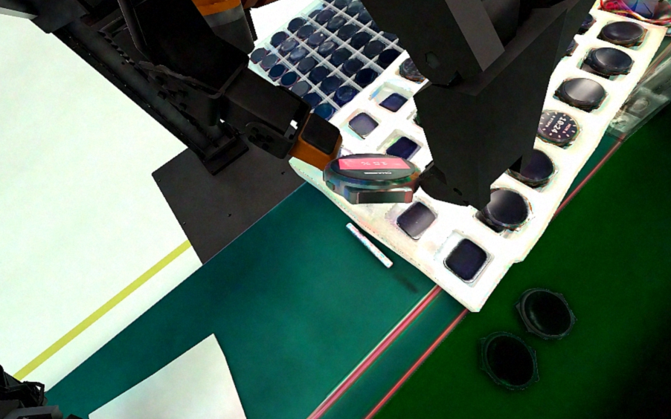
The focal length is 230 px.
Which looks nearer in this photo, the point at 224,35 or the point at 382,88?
the point at 224,35

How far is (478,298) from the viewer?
0.253 metres

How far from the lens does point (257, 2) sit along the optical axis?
0.305 m

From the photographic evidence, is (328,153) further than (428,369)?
No

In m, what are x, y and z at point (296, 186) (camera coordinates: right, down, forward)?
(-0.134, -0.081, 0.806)

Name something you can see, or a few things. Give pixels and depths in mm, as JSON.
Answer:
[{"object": "blister tray", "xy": [316, 7], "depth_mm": 715}, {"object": "black watch", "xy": [618, 66], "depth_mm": 320}, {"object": "marker", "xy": [376, 252], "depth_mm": 319}]

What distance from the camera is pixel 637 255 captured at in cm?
28.3

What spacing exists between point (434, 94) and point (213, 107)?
11.3 cm

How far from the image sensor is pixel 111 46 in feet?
1.772

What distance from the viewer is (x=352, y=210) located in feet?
1.029

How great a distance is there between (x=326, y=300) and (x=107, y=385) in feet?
1.007

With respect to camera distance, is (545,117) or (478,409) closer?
(478,409)

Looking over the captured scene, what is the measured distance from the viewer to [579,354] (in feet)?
0.846

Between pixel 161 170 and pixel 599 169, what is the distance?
4.020ft

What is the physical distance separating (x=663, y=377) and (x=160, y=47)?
509mm

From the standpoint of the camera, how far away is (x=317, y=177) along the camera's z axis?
343 mm

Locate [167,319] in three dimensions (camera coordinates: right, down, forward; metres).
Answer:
(-0.237, 0.155, 0.340)

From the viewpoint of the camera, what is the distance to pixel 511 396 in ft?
0.837
